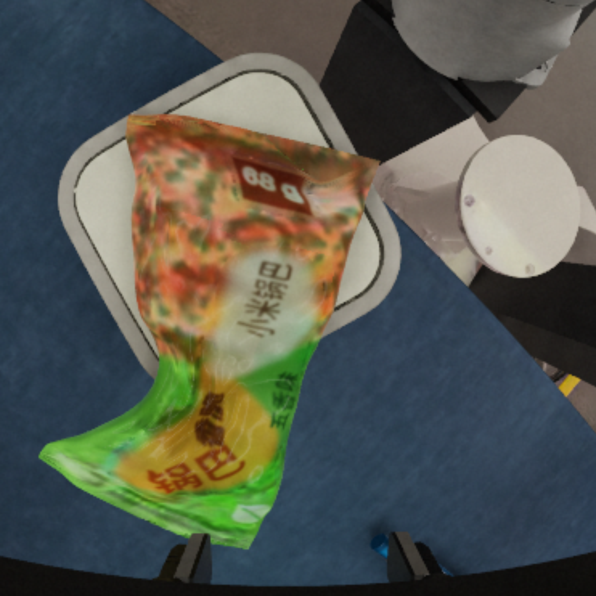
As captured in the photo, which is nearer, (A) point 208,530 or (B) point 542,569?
(B) point 542,569

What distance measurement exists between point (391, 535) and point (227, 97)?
206 mm

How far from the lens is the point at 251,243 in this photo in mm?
200

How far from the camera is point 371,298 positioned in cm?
24.3

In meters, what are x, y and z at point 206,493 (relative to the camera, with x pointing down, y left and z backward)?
(0.093, 0.043, -0.224)

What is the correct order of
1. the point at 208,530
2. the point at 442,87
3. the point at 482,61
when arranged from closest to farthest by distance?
the point at 208,530, the point at 482,61, the point at 442,87

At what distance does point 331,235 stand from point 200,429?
0.104 m

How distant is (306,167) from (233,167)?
34 mm

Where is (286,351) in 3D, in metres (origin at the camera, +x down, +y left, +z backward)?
(0.022, 0.005, -0.213)

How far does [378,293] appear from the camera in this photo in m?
0.243

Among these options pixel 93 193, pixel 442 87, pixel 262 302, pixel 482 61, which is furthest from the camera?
pixel 442 87

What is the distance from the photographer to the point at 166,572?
0.502 feet

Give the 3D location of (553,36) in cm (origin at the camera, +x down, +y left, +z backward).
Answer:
(-18.8, -18.5, -29.7)

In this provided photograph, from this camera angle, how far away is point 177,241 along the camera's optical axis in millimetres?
200

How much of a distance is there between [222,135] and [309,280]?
3.11 inches

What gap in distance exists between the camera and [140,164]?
0.700 ft

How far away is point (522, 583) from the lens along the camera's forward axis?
38 mm

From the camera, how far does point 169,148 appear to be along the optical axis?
0.218m

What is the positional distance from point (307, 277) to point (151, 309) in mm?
67

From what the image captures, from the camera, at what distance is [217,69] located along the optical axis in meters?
0.223

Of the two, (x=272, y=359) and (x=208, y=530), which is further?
(x=208, y=530)

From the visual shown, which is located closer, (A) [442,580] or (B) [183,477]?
(A) [442,580]

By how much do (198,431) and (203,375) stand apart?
0.028 metres
